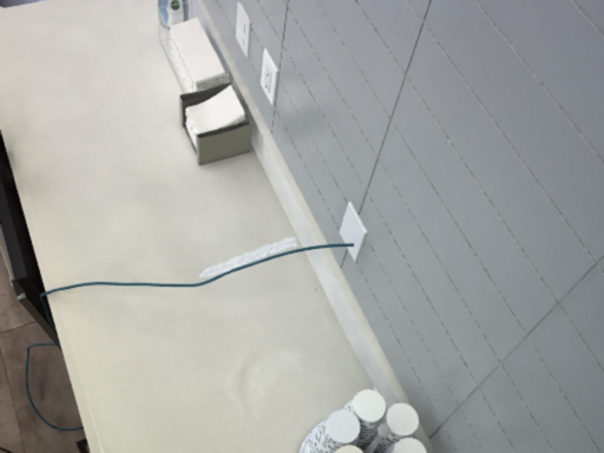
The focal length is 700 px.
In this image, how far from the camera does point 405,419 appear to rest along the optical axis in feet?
4.044

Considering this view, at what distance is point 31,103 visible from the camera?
71.25 inches

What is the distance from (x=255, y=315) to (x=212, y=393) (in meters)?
0.200

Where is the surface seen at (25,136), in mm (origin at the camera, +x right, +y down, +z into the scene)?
(-696, -227, 1751)

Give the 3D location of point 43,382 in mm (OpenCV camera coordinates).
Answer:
(-848, 512, 2279)

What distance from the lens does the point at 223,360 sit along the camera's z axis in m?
1.496

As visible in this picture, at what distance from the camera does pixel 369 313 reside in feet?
4.742

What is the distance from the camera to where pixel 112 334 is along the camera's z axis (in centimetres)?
149.9

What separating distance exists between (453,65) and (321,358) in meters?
0.806

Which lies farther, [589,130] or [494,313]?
[494,313]

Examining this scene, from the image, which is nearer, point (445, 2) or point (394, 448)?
point (445, 2)

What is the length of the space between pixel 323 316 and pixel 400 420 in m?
0.395

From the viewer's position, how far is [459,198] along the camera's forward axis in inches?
39.03

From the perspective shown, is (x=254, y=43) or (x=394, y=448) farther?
(x=254, y=43)

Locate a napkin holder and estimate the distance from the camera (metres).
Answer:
(214, 140), 1.703 metres

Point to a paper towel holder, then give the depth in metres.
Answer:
(208, 56), 1.800 metres

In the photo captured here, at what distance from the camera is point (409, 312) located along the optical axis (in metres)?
1.259

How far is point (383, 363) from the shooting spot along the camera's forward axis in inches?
56.10

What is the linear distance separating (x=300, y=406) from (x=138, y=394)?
0.336 m
